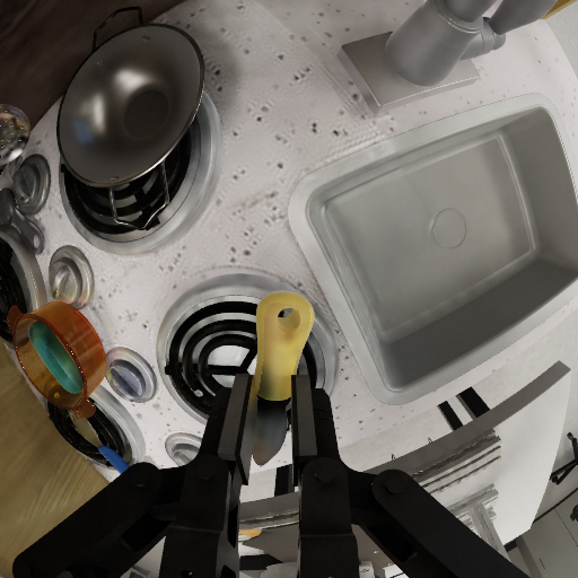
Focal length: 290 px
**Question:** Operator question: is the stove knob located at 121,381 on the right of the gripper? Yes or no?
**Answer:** No.

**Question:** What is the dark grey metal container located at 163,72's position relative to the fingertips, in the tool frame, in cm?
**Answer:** Looks like 6.9 centimetres to the left, 14.5 centimetres up and 9.7 centimetres forward.

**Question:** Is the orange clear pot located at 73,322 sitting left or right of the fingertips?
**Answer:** Left, judging by the image.

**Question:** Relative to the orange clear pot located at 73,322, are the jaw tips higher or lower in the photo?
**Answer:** In the photo, the jaw tips appear lower than the orange clear pot located at 73,322.

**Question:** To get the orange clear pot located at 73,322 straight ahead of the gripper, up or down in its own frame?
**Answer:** In gripper coordinates, the vertical direction toward the orange clear pot located at 73,322 is down.

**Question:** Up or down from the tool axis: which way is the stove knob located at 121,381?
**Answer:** For pointing at the stove knob located at 121,381, the required vertical shift in gripper coordinates is down.

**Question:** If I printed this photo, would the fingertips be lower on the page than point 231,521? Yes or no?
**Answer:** No.

